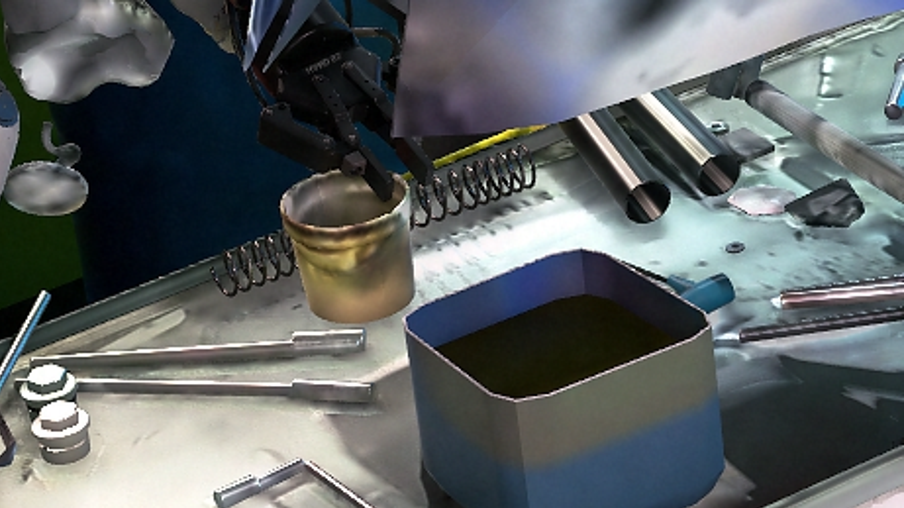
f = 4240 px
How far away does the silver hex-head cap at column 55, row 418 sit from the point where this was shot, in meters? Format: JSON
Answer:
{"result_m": 2.88}
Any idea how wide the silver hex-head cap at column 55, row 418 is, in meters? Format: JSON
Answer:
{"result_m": 0.04}
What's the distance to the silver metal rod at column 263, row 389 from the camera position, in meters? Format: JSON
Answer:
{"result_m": 2.92}
